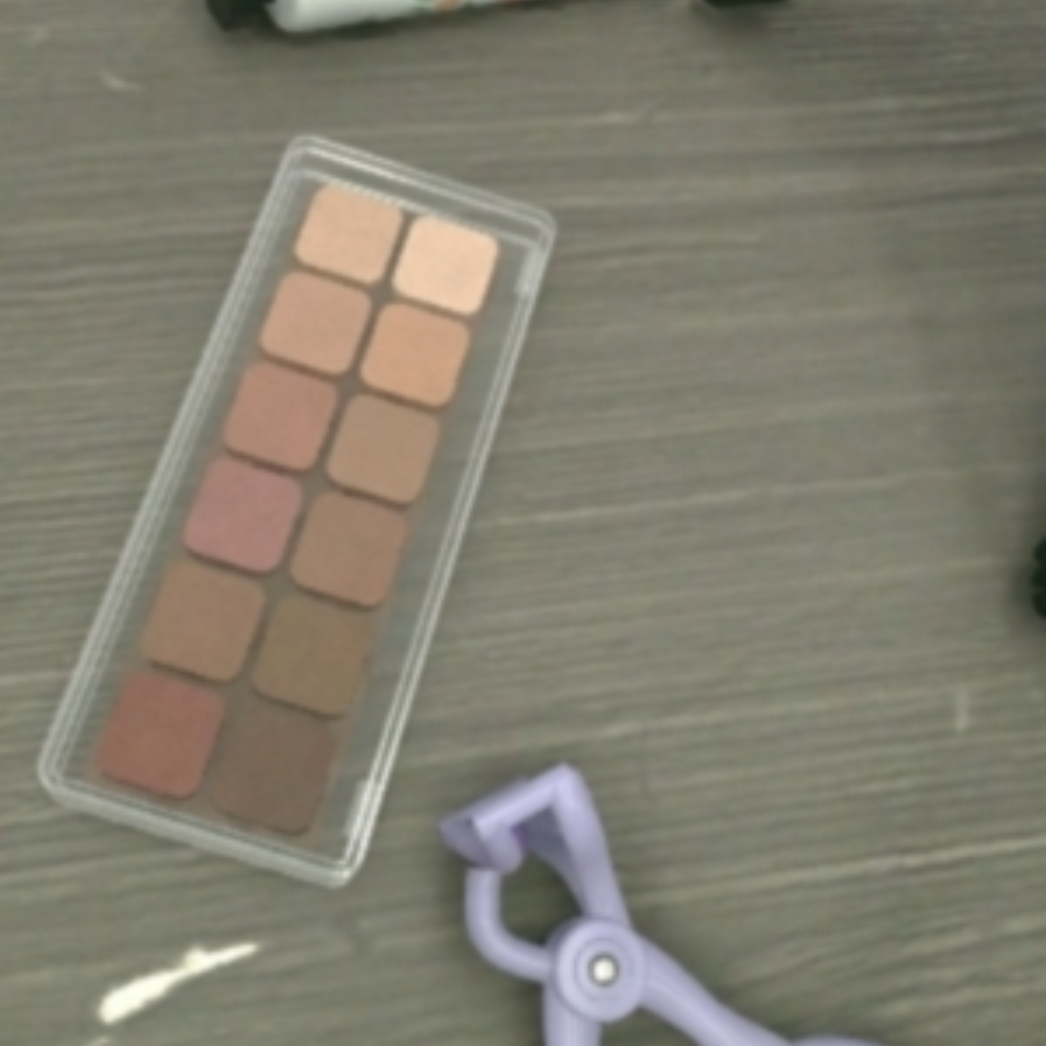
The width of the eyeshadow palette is 52 millimetres.
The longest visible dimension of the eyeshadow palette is 127 millimetres.
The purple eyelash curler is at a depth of 244 millimetres.
